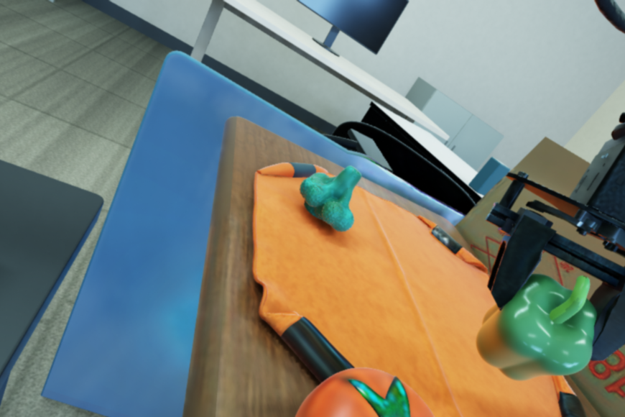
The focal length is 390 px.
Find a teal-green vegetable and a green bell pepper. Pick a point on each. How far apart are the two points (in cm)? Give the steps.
Teal-green vegetable: pixel (332, 195), depth ≈ 31.4 cm
Green bell pepper: pixel (523, 347), depth ≈ 18.0 cm
Gap across the image ≈ 12.0 cm
Depth gap = 31.4 − 18.0 = 13.4 cm
Distance = √(gap across the image² + depth gap²) = √(12.0² + 13.4²) = 18.0 cm
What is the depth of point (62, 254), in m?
0.249
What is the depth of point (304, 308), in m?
0.225
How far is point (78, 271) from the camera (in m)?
1.082
